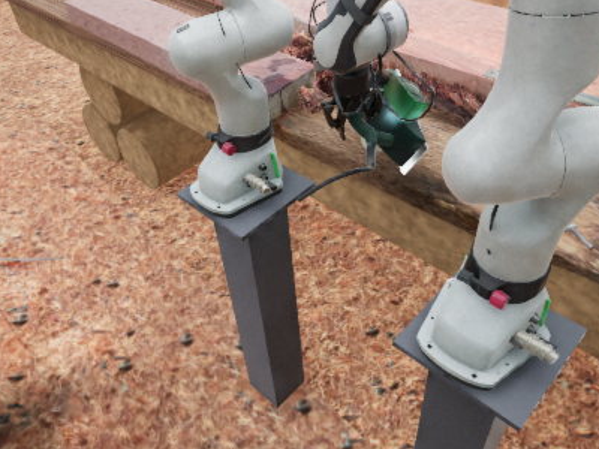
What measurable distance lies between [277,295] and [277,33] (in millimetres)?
704

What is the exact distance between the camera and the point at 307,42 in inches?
66.24

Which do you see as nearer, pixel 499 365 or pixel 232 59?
pixel 499 365

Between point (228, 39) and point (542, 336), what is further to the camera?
point (228, 39)

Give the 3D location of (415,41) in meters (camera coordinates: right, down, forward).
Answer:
(0.336, -0.533, 1.594)

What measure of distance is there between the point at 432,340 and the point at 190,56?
65.0 centimetres

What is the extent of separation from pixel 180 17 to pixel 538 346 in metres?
1.529

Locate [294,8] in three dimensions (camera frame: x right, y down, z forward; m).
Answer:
(-0.018, -0.729, 1.827)

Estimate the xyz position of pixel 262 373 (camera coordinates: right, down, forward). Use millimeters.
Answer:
(-114, 457, 1712)

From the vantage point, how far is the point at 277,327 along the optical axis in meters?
1.553

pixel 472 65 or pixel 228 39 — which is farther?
pixel 472 65

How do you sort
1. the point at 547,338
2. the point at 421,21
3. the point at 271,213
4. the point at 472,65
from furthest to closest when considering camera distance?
the point at 421,21
the point at 472,65
the point at 271,213
the point at 547,338

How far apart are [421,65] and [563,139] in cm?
90.4

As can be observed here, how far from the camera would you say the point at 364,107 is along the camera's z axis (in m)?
1.202

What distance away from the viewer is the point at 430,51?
1541mm

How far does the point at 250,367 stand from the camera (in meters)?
1.764

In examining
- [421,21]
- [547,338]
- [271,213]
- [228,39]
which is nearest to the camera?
[547,338]

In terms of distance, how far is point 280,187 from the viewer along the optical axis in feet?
4.059

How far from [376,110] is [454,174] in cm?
55.1

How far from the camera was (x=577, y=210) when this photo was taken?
74.6cm

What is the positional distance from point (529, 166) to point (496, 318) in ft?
0.900

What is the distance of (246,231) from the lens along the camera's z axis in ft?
3.830

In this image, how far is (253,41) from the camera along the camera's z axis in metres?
1.021
